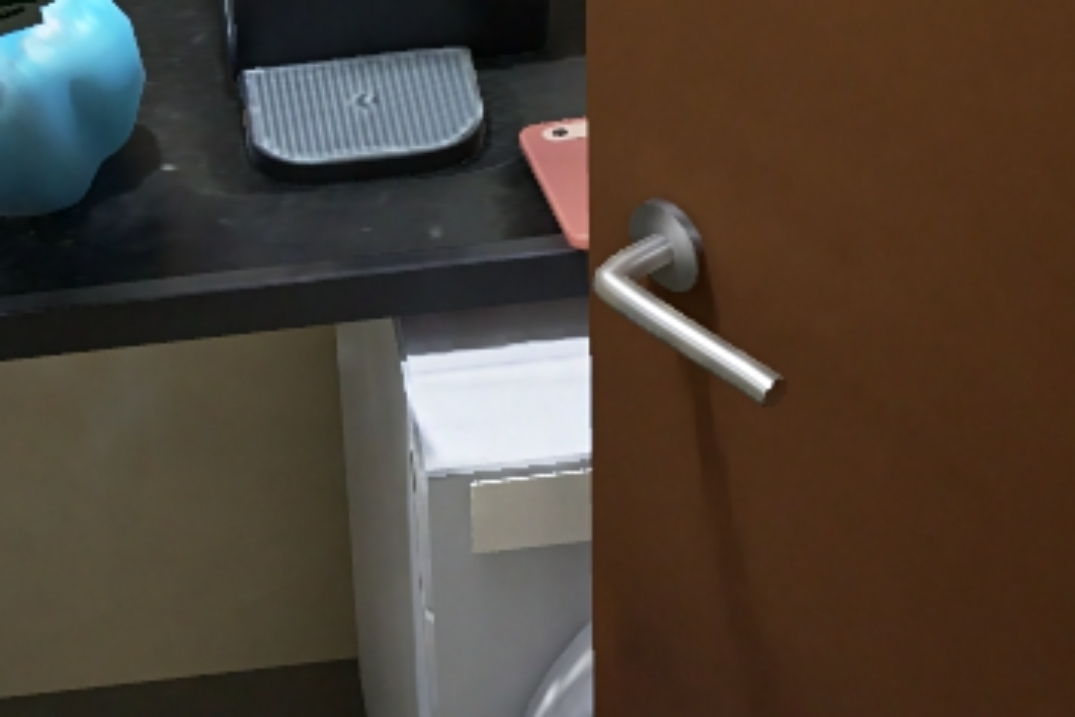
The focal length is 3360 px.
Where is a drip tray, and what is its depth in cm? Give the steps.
Location: (438, 116)
Edge pixels: (245, 133), (482, 104)
Size in pixels = √((482 − 245)² + (133 − 104)²) = 239 px
Physical size ≈ 15.4 cm
Depth = focal length × physical size ÷ size in pixels = 3360 × 15.4 ÷ 239 = 216.5 cm
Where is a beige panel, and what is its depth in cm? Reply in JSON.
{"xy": [523, 499], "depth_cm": 206.6}
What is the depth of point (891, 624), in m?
1.686
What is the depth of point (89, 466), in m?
2.924
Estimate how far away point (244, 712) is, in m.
3.044
